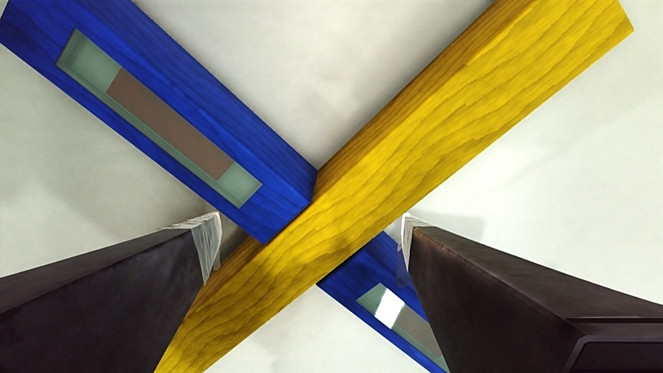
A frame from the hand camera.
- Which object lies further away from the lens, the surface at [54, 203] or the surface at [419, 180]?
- The surface at [54, 203].
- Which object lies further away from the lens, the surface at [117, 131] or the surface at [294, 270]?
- The surface at [294, 270].
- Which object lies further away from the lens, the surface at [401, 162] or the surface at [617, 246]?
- The surface at [617, 246].
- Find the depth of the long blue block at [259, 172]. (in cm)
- Approx. 10.2 cm.
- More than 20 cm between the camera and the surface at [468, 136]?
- Nope.
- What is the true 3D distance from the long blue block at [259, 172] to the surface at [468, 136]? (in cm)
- Approx. 6.9 cm.
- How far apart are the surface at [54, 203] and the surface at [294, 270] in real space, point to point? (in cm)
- Approx. 13.0 cm.
